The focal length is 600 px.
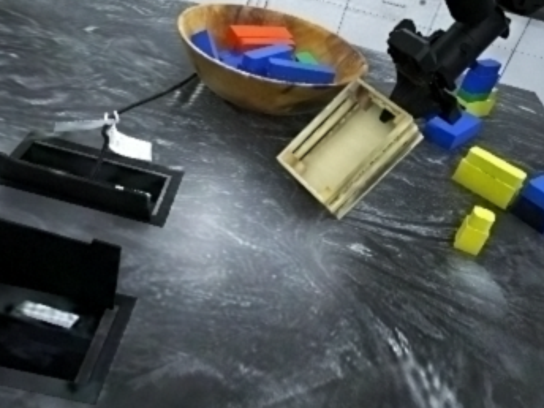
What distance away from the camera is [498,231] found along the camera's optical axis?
3.060 ft

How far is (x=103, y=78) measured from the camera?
100.5cm

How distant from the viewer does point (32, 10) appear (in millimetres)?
1157

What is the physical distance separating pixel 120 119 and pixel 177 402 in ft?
1.651

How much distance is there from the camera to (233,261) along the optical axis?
28.38 inches

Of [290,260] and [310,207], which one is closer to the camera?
[290,260]

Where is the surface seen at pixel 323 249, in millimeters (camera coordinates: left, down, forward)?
(-65, 58, 787)

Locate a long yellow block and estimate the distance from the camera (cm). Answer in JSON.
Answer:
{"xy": [481, 163], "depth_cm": 99.3}

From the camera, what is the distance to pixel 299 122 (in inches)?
41.59

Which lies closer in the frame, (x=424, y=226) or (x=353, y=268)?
(x=353, y=268)

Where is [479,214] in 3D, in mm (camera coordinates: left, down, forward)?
(-279, 14, 843)

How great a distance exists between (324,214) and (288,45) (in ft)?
1.477

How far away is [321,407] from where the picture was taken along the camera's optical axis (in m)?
0.587

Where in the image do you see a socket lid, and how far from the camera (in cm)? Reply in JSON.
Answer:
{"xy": [2, 253], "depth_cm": 58.2}

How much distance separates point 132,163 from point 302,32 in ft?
1.807

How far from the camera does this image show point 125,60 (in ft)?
3.541

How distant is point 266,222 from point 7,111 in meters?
0.414

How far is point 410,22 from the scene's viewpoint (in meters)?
0.861

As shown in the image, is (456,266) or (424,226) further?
(424,226)
